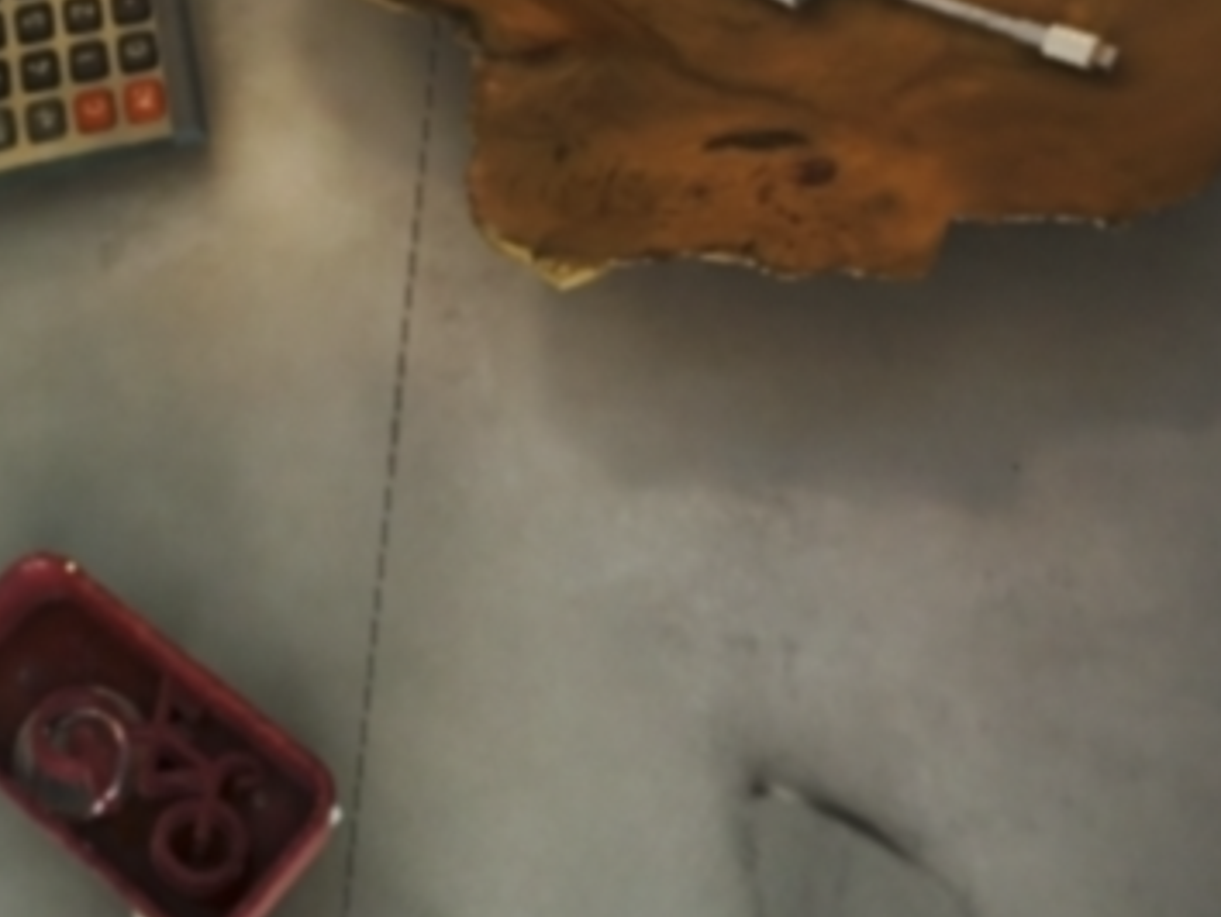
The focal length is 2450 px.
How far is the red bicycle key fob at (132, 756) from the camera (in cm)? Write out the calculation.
Physical span ≈ 5.3 cm
Edge pixels: (42, 703), (244, 822)
Span in the image = √((244 - 42)² + (822 - 703)²) = 234 px
Distance from the camera = focal length · physical span / span in the image = 2450 · 5.3 / 234 = 55.5 cm
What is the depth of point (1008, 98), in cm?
65.0
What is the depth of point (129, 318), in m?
0.663
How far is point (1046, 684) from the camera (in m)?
0.582
